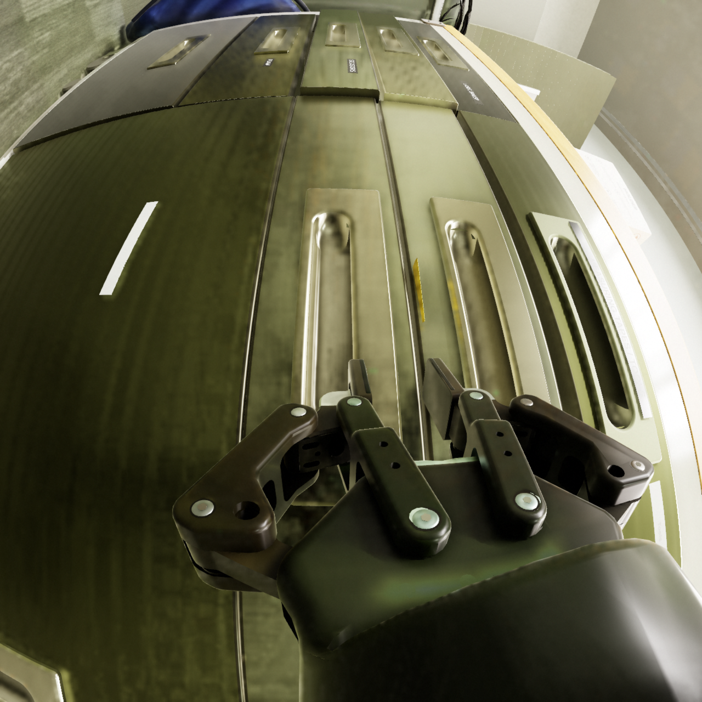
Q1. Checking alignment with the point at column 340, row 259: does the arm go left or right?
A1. Left

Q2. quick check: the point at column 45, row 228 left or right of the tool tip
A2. Left

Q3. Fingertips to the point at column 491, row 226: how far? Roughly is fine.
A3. 15 cm

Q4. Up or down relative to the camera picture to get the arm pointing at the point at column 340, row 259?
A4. Up

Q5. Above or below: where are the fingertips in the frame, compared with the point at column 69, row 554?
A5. Above

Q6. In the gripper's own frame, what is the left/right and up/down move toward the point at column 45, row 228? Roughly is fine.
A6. Left 28 cm / up 9 cm

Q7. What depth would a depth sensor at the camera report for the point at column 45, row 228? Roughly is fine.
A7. 22 cm

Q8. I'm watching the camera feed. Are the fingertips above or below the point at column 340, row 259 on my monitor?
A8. Below

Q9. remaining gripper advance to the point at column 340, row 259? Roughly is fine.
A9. 8 cm

